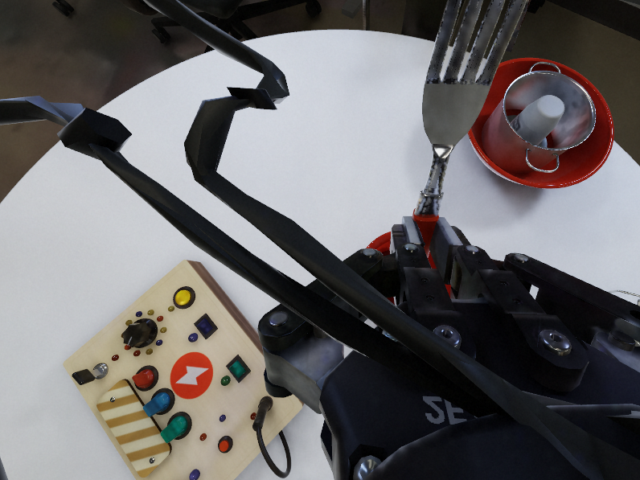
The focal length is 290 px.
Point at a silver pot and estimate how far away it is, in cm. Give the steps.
Location: (573, 100)
Edges: (505, 92), (565, 151)
Size in the image = sqrt((565 - 505)^2 + (151 - 92)^2) = 84 px
True size ≈ 8.5 cm
Depth = focal length * true size / size in the image = 290 * 8.5 / 84 = 29.3 cm
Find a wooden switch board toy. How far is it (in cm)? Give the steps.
Location: (174, 419)
Edges: (130, 304), (240, 473)
Size in the image = sqrt((240 - 130)^2 + (473 - 304)^2) = 202 px
True size ≈ 19.4 cm
Depth = focal length * true size / size in the image = 290 * 19.4 / 202 = 27.9 cm
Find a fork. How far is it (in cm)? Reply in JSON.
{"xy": [451, 121], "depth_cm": 12.1}
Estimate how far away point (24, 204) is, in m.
0.360
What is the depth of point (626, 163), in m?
0.365
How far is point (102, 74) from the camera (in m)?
1.273
